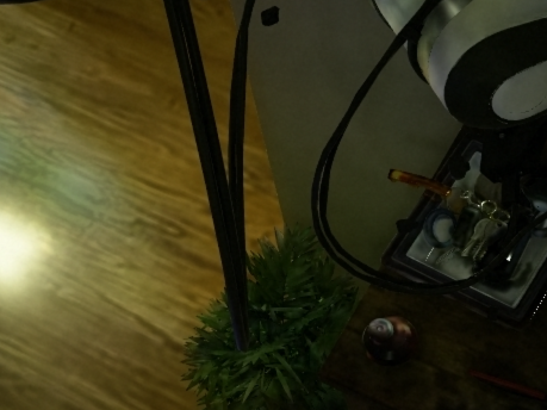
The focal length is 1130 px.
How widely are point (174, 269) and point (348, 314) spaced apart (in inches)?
24.77

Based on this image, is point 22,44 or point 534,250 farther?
point 22,44

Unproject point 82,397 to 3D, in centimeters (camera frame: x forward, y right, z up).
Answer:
(183.1, -30.8, -31.1)

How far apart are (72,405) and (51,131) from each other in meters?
0.571

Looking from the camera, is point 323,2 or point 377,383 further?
point 323,2

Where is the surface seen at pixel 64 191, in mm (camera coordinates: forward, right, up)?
(2066, -379, 25)

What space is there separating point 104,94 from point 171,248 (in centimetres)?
38.8

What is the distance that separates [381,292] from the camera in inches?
39.53

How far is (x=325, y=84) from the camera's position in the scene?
1275 millimetres

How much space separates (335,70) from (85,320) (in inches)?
33.16

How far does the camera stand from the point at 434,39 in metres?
0.751

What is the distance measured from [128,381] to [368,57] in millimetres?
850

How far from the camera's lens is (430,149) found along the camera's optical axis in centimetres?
126.8

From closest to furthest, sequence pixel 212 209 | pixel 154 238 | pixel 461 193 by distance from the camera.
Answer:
1. pixel 212 209
2. pixel 461 193
3. pixel 154 238

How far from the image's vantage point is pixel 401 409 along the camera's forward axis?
94.1 cm

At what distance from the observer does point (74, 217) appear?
2030mm

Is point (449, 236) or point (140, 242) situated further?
point (140, 242)

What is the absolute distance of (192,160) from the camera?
206.5 centimetres

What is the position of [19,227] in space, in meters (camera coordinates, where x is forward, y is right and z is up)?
(2.035, -0.455, -0.039)

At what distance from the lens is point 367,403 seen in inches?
37.85

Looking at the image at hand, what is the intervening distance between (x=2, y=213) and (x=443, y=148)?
1056 millimetres

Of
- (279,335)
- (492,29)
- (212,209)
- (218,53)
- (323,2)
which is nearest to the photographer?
(212,209)

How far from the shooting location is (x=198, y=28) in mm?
2243
